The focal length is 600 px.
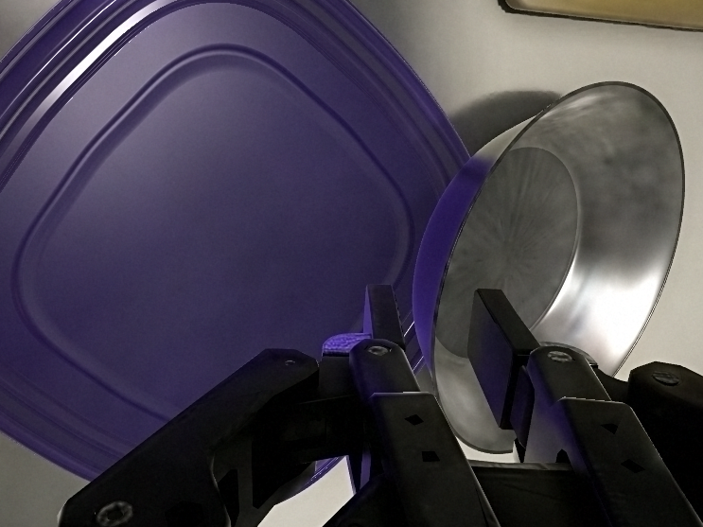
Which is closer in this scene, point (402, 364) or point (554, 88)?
point (402, 364)

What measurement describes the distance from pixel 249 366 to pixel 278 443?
1.8 centimetres

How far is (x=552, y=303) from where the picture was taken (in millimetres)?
262

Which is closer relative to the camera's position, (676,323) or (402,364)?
(402,364)

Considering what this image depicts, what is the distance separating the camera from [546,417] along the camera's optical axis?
11.4 centimetres

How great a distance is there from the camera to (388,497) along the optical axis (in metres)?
0.090

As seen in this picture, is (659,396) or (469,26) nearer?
(659,396)

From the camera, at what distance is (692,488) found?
0.413 ft

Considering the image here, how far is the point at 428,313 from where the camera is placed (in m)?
0.182

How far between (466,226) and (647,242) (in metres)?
0.088

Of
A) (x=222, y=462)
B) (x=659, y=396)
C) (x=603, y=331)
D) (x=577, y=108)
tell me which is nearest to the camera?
(x=222, y=462)

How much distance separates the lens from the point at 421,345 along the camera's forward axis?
0.199 m

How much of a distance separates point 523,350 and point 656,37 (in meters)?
0.176

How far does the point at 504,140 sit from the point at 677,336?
0.599ft

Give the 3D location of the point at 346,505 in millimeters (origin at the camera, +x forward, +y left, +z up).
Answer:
(89, 1, -36)

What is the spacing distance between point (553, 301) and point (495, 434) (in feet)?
0.228

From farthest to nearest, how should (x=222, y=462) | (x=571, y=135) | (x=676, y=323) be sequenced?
1. (x=676, y=323)
2. (x=571, y=135)
3. (x=222, y=462)

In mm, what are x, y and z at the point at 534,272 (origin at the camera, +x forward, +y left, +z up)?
(245, -72, -3)

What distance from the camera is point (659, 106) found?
209mm

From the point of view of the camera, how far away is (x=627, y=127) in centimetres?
22.0

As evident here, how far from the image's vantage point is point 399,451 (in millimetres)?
89

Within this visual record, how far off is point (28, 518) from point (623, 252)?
0.243 meters

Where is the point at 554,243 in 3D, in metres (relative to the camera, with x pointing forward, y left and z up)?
(0.248, -0.081, 0.008)
